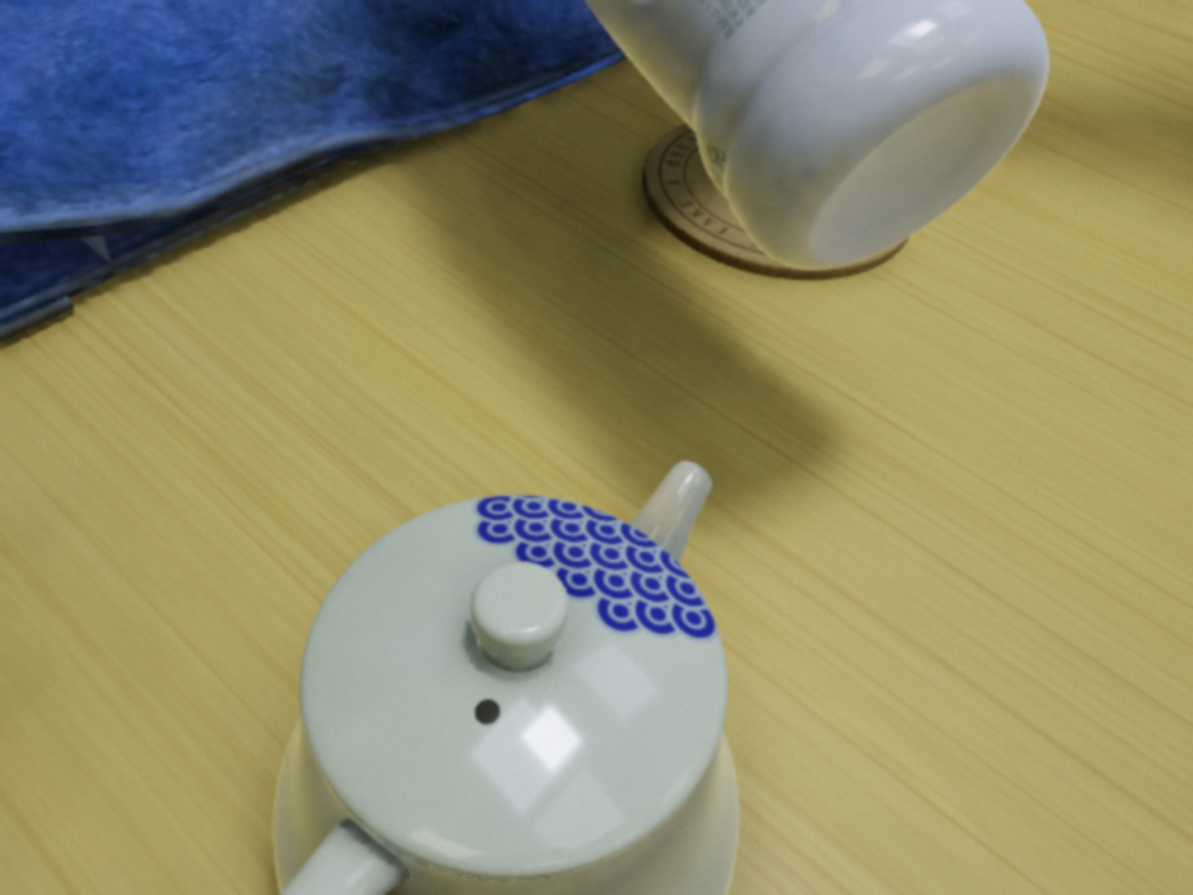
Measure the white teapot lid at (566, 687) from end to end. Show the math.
True size ≈ 6.2 cm
Opposite edges: (300, 687), (726, 687)
Size in pixels = 726 - 300 = 426 px
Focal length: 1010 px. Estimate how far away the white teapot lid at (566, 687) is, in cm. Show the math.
Distance = focal length · true size / size in pixels = 1010 · 6.2 / 426 = 14.7 cm
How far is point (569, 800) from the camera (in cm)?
13.4
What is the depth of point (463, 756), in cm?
13.5
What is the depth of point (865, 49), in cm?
17.2
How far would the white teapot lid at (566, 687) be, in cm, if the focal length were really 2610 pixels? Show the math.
Distance = focal length · true size / size in pixels = 2610 · 6.2 / 426 = 38.0 cm
